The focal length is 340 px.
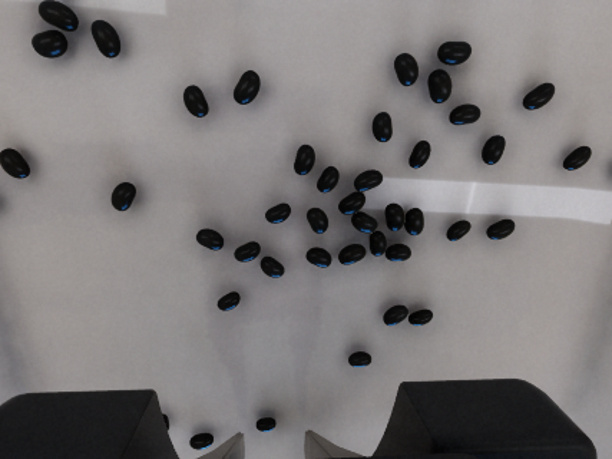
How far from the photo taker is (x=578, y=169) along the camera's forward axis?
128mm

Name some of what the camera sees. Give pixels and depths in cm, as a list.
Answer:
- black bean (304, 161): 10.8 cm

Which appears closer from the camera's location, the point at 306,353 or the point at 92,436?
the point at 92,436

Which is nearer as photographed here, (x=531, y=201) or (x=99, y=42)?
(x=99, y=42)

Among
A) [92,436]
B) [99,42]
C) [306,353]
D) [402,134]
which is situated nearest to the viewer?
[92,436]

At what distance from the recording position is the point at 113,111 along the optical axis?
10.1 cm

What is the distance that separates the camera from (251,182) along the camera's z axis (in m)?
0.11

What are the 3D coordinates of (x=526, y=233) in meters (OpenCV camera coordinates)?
(0.082, 0.001, 0.134)

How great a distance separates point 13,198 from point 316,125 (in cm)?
9.9

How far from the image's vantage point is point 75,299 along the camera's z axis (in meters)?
0.12

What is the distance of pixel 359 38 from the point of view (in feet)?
0.34

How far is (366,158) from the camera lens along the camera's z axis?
0.381ft

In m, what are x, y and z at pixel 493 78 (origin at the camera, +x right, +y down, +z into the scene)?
(0.060, -0.048, 0.113)

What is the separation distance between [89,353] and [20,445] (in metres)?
0.11

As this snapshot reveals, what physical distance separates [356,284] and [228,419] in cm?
8.1

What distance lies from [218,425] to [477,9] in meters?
0.18

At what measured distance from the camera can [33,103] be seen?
97mm

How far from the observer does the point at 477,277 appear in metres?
0.14
